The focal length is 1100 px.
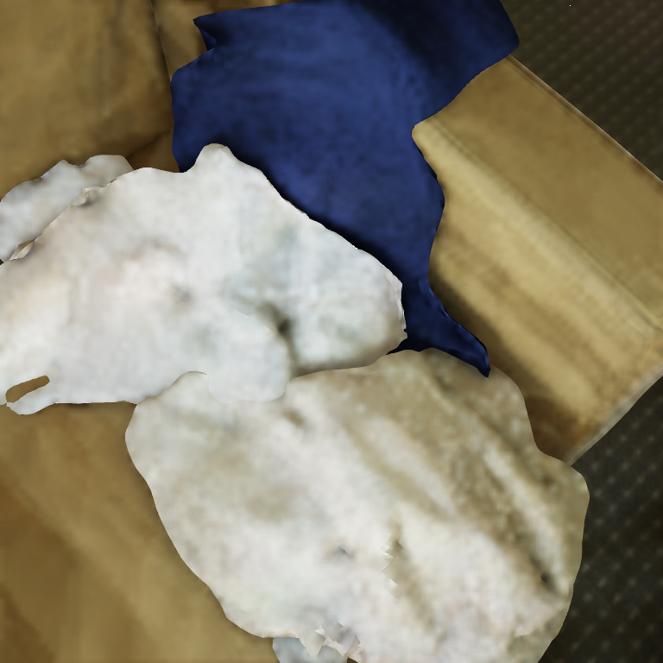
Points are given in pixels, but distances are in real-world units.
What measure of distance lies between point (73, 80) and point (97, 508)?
1.161ft

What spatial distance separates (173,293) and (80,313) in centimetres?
9.3

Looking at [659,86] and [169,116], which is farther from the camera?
[659,86]

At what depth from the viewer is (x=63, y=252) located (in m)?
0.900

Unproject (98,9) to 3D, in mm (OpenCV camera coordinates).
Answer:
(-189, -262, 894)

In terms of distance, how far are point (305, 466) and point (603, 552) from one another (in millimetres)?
700

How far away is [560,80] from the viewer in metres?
1.662

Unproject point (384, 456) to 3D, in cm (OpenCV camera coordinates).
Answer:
(3.7, 8.7, 76.5)

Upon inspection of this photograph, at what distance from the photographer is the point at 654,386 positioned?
145.8 cm

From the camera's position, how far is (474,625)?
779 mm

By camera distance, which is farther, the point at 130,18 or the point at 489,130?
the point at 130,18

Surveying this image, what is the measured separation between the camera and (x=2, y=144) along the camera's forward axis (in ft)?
2.957

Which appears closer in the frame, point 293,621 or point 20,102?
point 293,621

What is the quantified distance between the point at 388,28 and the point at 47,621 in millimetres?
492

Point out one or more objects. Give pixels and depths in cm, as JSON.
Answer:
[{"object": "crumpled clothes", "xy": [369, 479], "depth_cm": 75.1}, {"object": "white shirt", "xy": [237, 289], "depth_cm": 80.9}]

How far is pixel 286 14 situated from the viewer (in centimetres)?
79.8

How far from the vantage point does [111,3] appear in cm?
90.3

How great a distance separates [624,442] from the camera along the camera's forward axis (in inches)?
55.91
